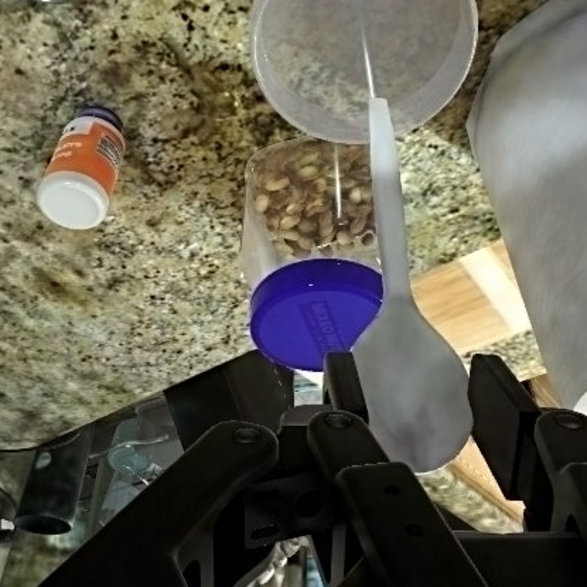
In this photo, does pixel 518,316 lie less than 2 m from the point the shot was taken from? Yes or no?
Yes.
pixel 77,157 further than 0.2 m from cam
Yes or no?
Yes.
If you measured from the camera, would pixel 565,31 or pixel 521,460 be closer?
Pixel 521,460.
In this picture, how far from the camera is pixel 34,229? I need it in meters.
~0.624 m.
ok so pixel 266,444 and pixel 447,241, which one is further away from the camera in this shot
Pixel 447,241.
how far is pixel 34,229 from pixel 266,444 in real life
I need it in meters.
~0.578 m.
